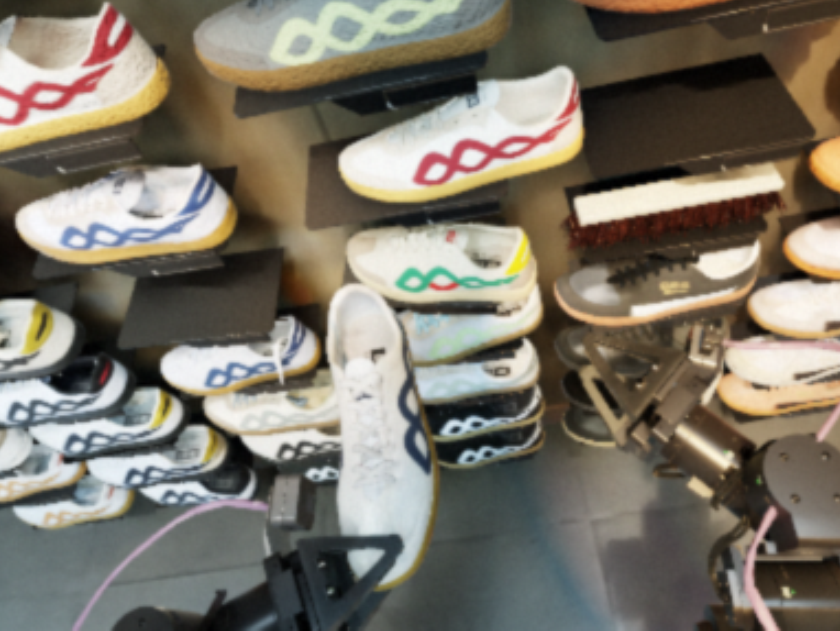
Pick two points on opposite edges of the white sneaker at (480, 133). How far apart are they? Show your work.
True span ≈ 24.5 cm
Edge pixels: (341, 173), (580, 106)
Span in the image = √((580 - 341)² + (173 - 106)²) = 248 px
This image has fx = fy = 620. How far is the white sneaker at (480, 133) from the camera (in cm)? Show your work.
Depth = focal length · true span / span in the image = 620 · 24.5 / 248 = 61.2 cm
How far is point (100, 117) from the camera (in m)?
0.524
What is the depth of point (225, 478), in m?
1.332
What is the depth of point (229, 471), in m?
1.339
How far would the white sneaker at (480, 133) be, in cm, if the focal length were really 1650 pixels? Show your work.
Depth = focal length · true span / span in the image = 1650 · 24.5 / 248 = 163.0 cm
